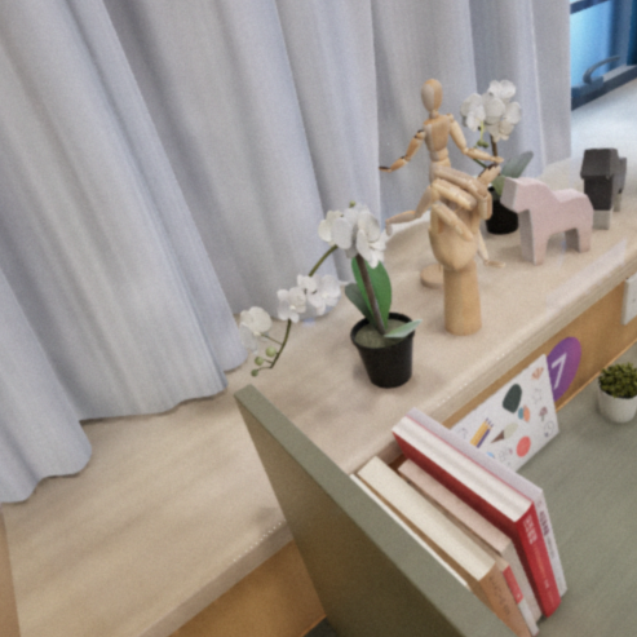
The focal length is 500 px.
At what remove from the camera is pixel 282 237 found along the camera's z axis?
78.2 centimetres

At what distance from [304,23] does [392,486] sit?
0.64 meters

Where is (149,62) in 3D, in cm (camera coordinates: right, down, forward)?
(-23.9, -36.1, 69.1)

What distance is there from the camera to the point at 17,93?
0.51 meters

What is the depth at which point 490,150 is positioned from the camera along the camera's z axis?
115.2cm

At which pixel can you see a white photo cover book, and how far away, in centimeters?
(455, 438), 53.8 centimeters

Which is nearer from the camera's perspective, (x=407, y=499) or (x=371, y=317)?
(x=407, y=499)

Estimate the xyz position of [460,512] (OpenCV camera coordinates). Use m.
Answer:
(0.142, 0.194, 0.502)

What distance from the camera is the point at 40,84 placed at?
0.52m

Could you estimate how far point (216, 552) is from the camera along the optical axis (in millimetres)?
514

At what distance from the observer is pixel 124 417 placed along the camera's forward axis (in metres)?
0.74

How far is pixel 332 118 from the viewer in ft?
2.53

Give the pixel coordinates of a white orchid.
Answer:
(383, 355)

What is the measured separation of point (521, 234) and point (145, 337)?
2.053 ft

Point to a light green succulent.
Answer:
(614,386)

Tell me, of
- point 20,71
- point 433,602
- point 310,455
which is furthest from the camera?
point 20,71

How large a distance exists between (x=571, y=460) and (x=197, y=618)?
1.869 ft

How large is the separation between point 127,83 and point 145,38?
142 mm

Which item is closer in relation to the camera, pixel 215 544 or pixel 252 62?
pixel 215 544

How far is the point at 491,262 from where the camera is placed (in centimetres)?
76.8
